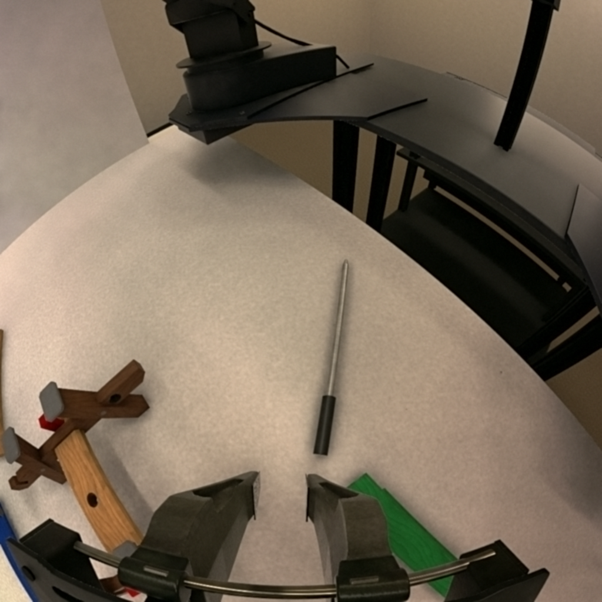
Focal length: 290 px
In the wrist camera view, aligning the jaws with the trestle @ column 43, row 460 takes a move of 0.203 meters to the left and 0.033 meters down.
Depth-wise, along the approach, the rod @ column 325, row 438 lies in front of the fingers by 0.056 meters.
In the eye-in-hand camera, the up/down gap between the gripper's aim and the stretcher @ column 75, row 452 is 0.016 meters down.
